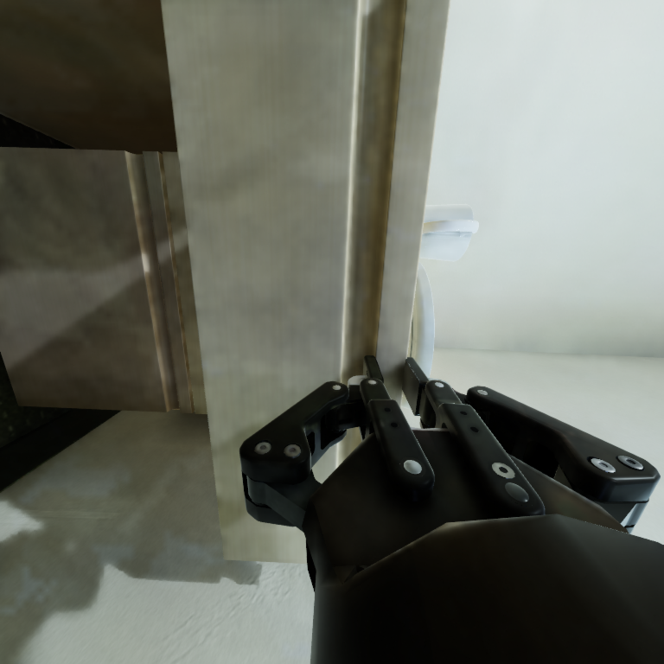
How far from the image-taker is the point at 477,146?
947 millimetres

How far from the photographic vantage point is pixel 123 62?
0.926 feet

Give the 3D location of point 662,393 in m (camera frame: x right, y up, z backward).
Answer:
(1.063, -0.199, -0.794)

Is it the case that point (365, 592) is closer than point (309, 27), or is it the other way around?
point (365, 592)

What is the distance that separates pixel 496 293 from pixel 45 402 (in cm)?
141.8

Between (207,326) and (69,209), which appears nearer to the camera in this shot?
(207,326)

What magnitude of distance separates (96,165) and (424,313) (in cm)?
47.2

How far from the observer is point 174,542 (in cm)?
31.9

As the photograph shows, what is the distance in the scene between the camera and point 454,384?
2.607 ft

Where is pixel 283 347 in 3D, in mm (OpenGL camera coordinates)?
(-32, -10, -161)

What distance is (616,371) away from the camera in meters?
0.965

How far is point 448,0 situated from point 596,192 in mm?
1378

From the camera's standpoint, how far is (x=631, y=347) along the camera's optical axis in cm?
114.4

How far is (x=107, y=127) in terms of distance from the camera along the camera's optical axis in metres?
0.424

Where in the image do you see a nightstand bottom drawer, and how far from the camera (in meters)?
(78, 315), 0.376 meters

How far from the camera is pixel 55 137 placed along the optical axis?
467 mm

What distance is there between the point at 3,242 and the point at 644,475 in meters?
0.646

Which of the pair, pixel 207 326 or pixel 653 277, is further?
pixel 653 277
